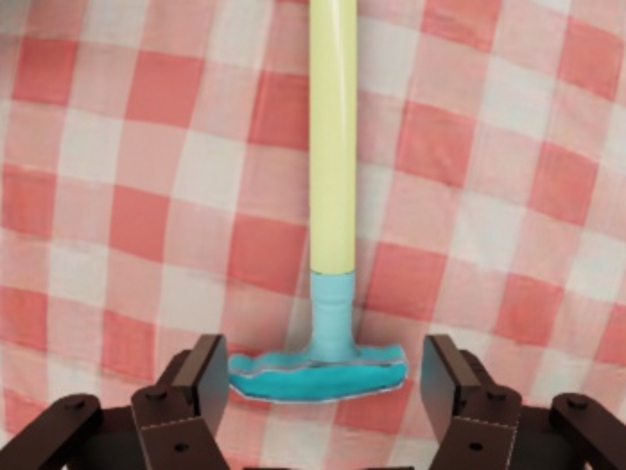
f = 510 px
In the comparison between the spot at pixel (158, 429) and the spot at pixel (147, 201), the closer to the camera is the spot at pixel (158, 429).
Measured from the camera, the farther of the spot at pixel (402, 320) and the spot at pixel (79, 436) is the spot at pixel (402, 320).
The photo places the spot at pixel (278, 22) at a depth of 20.1 cm.
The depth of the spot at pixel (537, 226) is 21.4 cm.
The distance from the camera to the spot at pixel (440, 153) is 20.9 cm.
